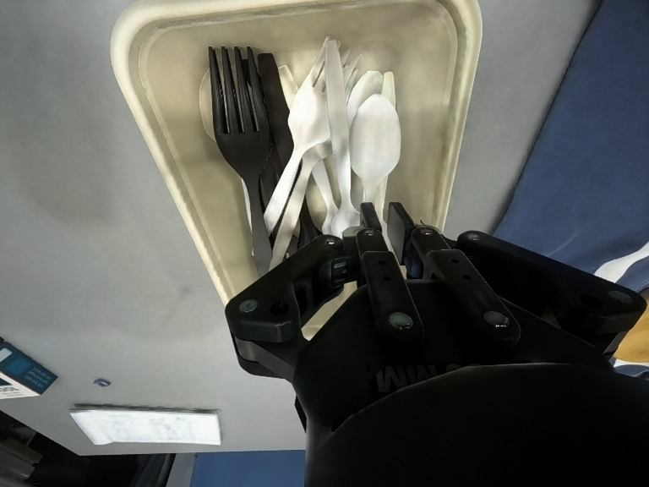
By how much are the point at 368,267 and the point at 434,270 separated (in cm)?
2.5

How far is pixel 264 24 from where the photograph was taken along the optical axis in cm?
11.7

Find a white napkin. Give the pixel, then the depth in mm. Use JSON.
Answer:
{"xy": [95, 426], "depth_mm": 451}

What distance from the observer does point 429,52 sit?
13.1cm

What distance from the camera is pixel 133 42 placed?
0.111 meters

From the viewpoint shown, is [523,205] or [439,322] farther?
[523,205]

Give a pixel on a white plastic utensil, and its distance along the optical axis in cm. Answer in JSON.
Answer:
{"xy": [319, 150], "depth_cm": 17.4}

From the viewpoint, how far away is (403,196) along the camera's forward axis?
0.190m

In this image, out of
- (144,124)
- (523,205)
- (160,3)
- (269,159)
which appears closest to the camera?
(160,3)

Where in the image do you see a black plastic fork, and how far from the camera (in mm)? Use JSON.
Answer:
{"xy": [251, 161], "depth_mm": 161}

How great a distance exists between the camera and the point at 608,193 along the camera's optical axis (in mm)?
209

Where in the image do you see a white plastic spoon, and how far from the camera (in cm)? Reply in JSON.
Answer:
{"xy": [371, 117], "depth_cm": 16.0}

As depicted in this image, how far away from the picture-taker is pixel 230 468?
2.312 ft

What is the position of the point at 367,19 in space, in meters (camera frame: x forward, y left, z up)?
(0.122, -0.019, 0.097)

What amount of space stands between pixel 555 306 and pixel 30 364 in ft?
1.687

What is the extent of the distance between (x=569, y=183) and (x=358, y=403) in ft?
0.768

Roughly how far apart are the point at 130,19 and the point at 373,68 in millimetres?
116

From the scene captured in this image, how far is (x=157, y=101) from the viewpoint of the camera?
131 mm

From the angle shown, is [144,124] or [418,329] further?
[144,124]

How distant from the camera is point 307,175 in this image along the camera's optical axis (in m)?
0.181

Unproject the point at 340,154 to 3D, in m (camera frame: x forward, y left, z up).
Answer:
(0.169, -0.010, 0.054)
